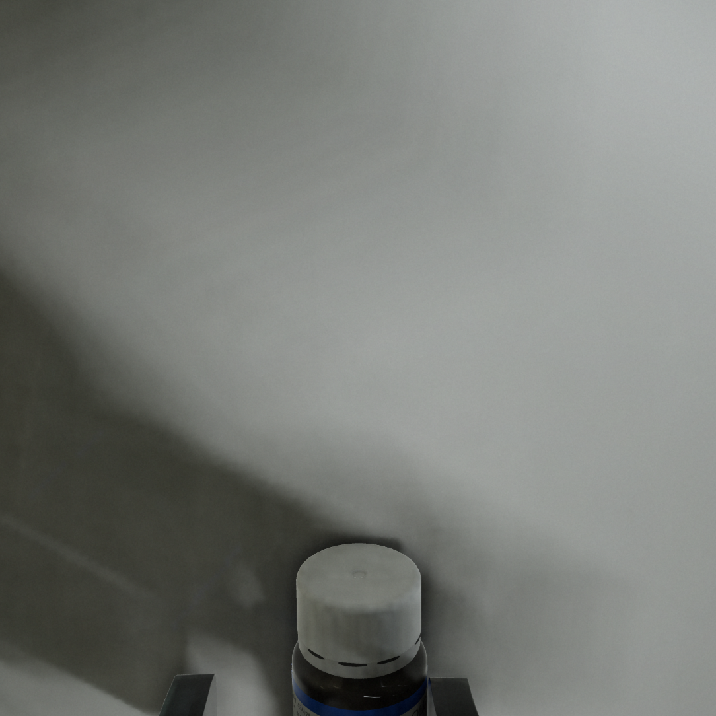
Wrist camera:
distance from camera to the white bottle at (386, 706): 0.169 meters
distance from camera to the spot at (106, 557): 0.185 meters
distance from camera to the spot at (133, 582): 0.187 meters
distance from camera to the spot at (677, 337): 0.172 meters
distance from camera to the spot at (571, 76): 0.157 meters
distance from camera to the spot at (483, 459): 0.179 meters
